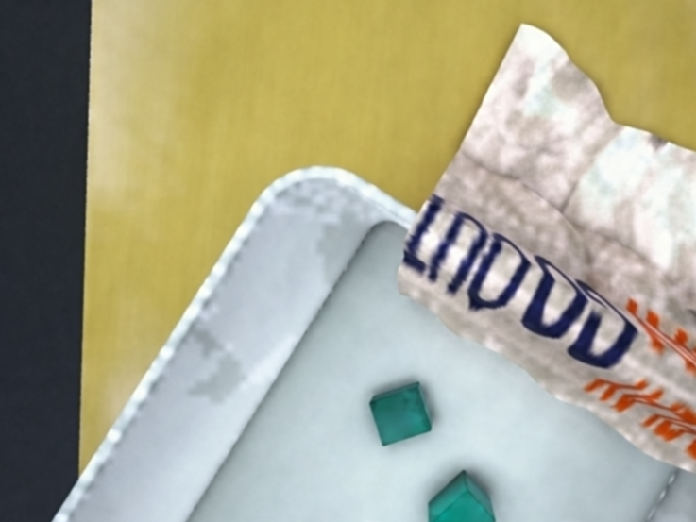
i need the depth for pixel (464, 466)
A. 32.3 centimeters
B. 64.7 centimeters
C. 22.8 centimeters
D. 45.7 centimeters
A. 32.3 centimeters
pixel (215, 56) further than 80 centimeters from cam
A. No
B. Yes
A. No
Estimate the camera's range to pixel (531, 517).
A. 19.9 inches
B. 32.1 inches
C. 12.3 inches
C. 12.3 inches
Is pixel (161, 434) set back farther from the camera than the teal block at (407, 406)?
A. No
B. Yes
A. No
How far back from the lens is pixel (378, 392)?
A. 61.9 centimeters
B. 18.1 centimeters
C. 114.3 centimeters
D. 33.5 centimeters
D. 33.5 centimeters
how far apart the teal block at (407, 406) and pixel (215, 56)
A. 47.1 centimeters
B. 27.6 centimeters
B. 27.6 centimeters
